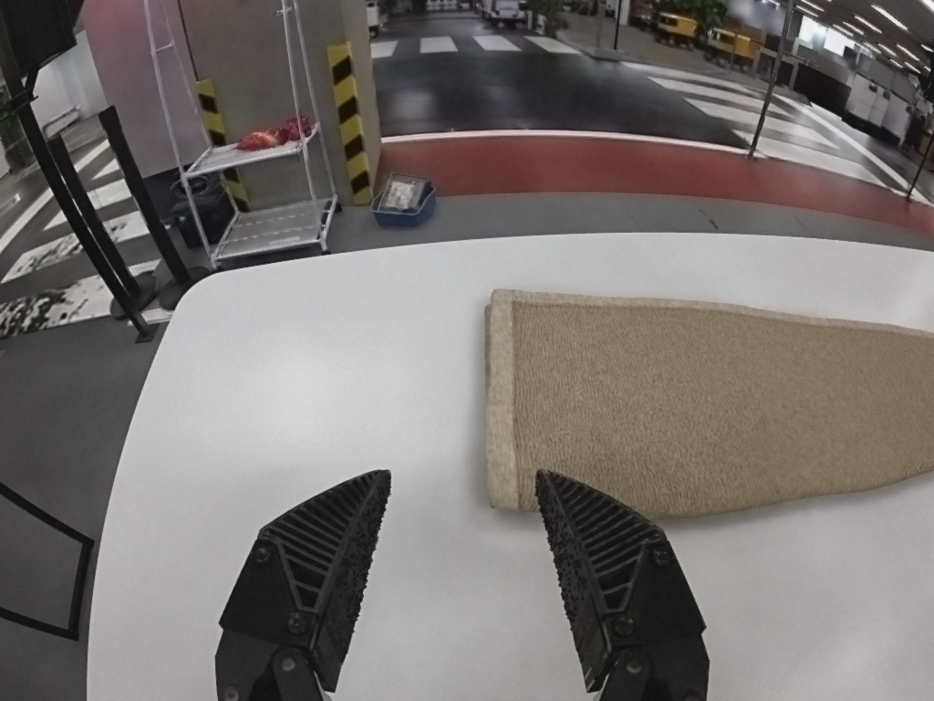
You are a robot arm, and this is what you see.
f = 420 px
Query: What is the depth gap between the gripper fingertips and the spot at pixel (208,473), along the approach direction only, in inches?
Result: Approximately 1.8 inches.
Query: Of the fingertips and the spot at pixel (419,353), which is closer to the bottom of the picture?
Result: The fingertips.
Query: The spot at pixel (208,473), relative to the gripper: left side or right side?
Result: Left.
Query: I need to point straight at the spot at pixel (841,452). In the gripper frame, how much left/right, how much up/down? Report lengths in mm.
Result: Right by 253 millimeters, down by 39 millimeters.
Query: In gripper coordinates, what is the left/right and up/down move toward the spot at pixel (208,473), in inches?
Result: Left by 6.1 inches, down by 2.0 inches.
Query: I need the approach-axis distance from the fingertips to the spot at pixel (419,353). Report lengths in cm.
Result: Approximately 12.8 centimeters.
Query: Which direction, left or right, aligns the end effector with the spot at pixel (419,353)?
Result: Left.
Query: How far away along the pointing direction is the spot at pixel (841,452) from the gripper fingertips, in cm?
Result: Approximately 3.3 centimeters.
